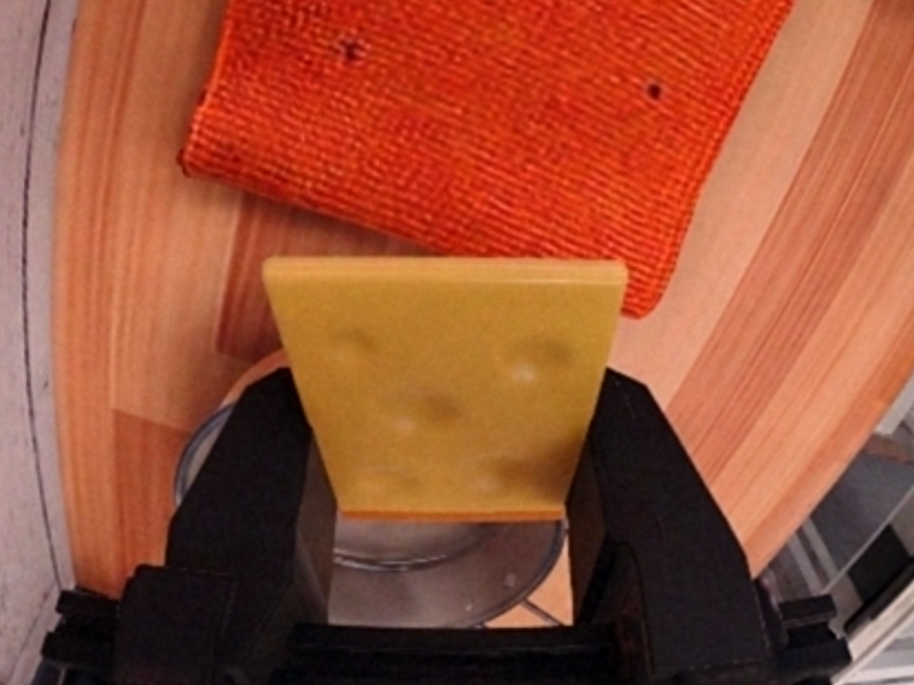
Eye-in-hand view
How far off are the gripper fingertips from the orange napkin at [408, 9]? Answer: My estimate: 7.7 centimetres.
